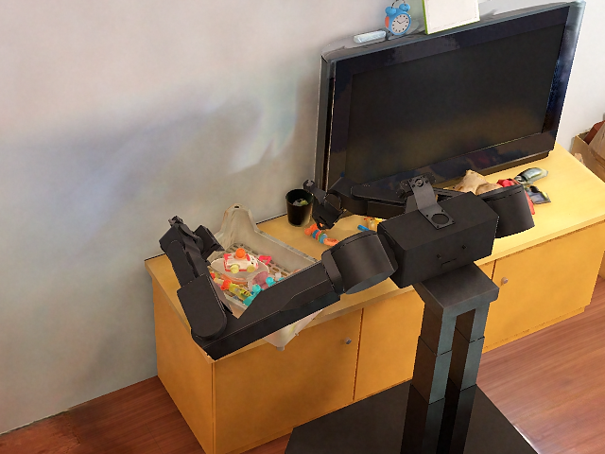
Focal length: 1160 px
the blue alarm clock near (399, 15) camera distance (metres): 3.2
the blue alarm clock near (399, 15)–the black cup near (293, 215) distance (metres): 0.7
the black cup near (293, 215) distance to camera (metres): 3.4
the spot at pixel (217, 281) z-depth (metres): 3.2
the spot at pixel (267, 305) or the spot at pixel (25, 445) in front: spot at pixel (267, 305)
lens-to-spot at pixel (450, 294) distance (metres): 2.6
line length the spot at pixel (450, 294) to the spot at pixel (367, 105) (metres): 0.8
